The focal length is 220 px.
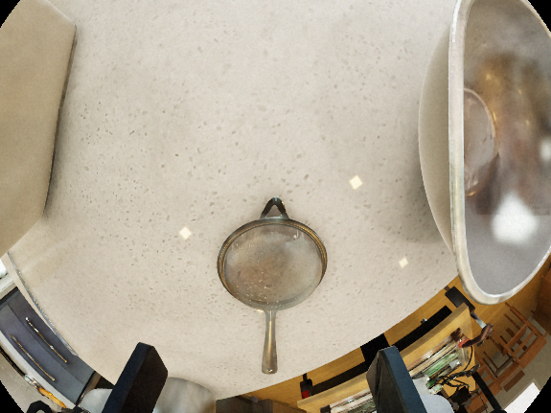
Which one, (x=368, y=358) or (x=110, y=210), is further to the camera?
(x=368, y=358)

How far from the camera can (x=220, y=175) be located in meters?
0.135

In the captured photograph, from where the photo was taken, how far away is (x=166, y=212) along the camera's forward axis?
14.1 cm

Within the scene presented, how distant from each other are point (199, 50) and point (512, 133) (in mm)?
263

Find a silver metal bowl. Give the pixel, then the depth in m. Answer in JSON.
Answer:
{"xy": [495, 195], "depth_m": 0.131}

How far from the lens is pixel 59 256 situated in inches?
6.01

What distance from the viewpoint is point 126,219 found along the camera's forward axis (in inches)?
5.59

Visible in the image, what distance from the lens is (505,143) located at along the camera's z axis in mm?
120

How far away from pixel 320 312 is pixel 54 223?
0.263 m

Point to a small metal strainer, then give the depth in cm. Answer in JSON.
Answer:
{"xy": [245, 268], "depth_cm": 13.2}

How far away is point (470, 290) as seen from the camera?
7.5 cm

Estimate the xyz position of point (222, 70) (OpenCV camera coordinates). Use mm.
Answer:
(-32, -82, 115)

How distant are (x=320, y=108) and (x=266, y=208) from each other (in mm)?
69

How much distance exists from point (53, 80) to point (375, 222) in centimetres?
26.2

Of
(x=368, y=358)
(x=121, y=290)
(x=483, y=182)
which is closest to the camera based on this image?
(x=483, y=182)

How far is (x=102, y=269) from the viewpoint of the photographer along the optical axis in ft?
0.510

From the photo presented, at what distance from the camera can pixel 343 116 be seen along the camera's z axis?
0.125 m

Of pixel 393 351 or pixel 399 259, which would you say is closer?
pixel 393 351

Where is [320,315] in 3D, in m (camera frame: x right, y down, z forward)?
(0.038, 0.091, 0.170)
